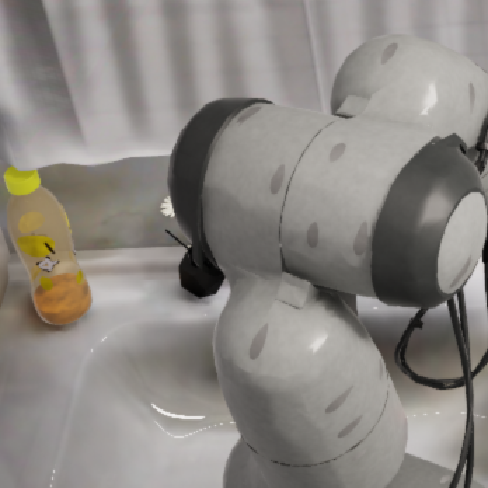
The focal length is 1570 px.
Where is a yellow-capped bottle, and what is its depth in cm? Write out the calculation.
Pixel: (39, 234)
Edges: (22, 264), (74, 247)
Apparent span = √((74 - 22)² + (264 - 247)²) = 55 px
Real span ≈ 6.2 cm
Distance = focal length × real span / apparent span = 1570 × 6.2 / 55 = 177.0 cm
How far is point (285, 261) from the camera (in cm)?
99.9
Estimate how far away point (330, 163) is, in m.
0.977
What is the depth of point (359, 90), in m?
1.054
